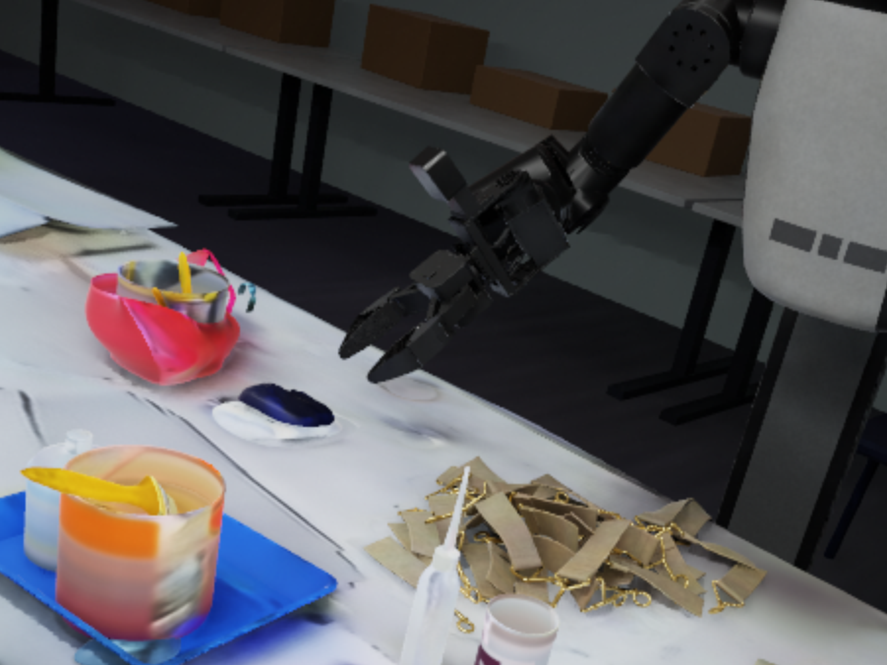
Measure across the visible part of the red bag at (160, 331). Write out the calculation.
Actual size ≈ 19.7 cm
Edges: (88, 324), (237, 339)
Size in pixels = sqrt((237 - 88)^2 + (339 - 324)^2) = 150 px
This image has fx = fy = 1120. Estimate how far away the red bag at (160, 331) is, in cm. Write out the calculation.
Depth = focal length * actual size / size in pixels = 1120 * 19.7 / 150 = 147.1 cm
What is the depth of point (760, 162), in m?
1.25
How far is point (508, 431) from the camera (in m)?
1.52
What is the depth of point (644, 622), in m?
1.13
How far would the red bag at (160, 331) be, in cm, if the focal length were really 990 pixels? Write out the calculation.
Depth = focal length * actual size / size in pixels = 990 * 19.7 / 150 = 130.0 cm
